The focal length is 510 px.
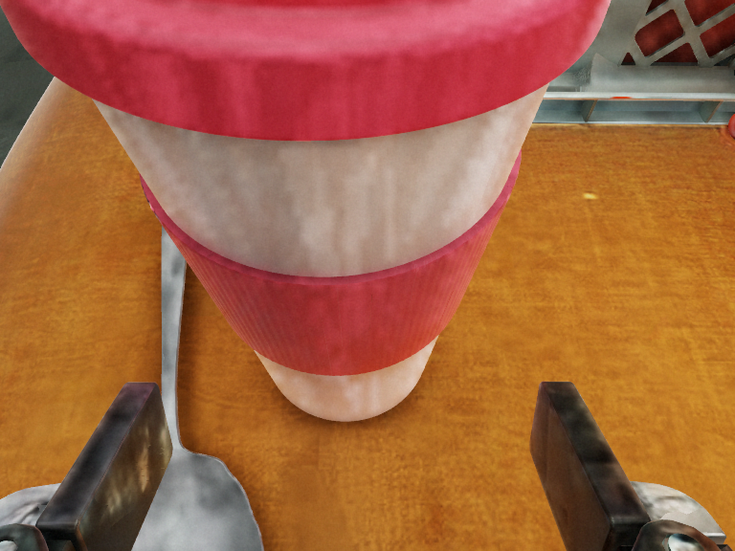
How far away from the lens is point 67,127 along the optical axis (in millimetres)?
312

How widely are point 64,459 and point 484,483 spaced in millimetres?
158

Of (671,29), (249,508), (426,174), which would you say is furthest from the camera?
(671,29)

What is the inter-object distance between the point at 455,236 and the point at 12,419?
0.20 meters

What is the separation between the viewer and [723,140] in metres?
0.29

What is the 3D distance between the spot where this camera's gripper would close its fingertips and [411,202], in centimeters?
6.5

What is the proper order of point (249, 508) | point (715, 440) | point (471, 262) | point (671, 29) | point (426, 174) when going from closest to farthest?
point (426, 174) < point (471, 262) < point (249, 508) < point (715, 440) < point (671, 29)

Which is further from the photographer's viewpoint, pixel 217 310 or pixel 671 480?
pixel 217 310

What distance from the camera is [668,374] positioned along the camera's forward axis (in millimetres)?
208

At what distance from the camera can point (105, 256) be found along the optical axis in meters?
0.24

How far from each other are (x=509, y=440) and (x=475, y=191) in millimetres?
137

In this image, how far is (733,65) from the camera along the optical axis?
0.28m

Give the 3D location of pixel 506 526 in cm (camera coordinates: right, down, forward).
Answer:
(4.9, 8.8, 17.8)

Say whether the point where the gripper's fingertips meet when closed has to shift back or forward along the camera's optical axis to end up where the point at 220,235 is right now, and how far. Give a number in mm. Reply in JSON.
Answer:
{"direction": "back", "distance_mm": 41}

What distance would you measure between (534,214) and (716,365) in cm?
10.1

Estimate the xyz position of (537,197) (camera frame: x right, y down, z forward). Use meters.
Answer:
(0.087, -0.040, 0.260)

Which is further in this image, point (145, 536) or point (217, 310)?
point (217, 310)

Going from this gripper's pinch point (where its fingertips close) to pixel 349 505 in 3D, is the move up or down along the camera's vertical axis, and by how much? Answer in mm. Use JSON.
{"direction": "down", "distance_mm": 55}

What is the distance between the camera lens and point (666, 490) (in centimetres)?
8.9

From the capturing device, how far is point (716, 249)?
0.24 meters

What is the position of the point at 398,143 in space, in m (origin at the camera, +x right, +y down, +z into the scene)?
(0.004, -0.017, 0.066)

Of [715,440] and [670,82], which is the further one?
[670,82]

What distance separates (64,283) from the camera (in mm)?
239

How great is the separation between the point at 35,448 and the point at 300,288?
166 mm

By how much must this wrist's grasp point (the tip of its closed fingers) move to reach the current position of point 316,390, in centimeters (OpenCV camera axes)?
(-1.1, 1.0, 3.3)

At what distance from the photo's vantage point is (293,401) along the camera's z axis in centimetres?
19.3
